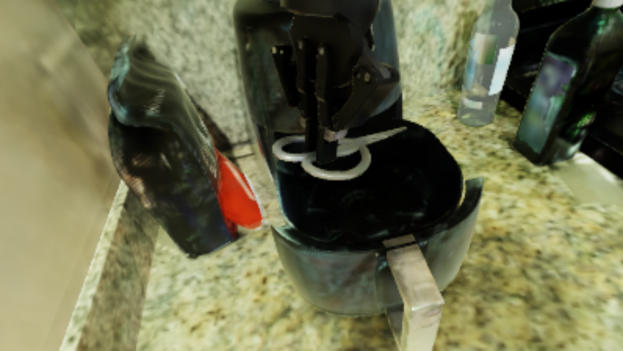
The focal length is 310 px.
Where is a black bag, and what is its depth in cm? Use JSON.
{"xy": [185, 187], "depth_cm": 47.5}
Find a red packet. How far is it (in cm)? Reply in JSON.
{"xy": [237, 204], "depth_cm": 53.3}
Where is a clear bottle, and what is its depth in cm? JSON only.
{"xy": [495, 25], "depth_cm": 52.7}
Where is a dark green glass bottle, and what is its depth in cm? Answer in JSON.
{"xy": [594, 38], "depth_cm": 40.6}
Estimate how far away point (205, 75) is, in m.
0.629
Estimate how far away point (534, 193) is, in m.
0.514
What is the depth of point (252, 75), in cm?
43.3
